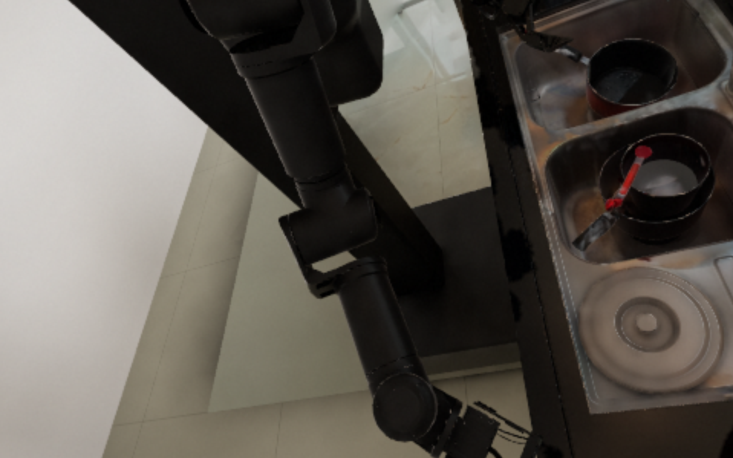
Input: Now determine: the pot lid at (640,322) or point (237,137), which is farther from the camera?
Output: Of the pot lid at (640,322) and point (237,137), the more remote from the camera is point (237,137).
Input: Tell me how far into the scene point (531,251) sits, measured from the camera.
Output: The distance from the camera to point (531,251) comes out to 73.4 centimeters.
Input: In terms of distance from the camera, by what margin does point (338,408) exceed point (625,279)?
Output: The extra depth of point (338,408) over point (625,279) is 111.6 centimeters.
Input: What's the depth to point (389,256)?
Output: The camera is separated from point (389,256) by 127.7 centimeters.
Input: Compute the depth of point (215,68) in camera coordinates.
Output: The camera sees point (215,68) at a depth of 75.5 centimeters.
Input: Point (640,271) is how far from the camera?
Output: Measured from the camera, point (640,271) is 64.9 centimeters away.
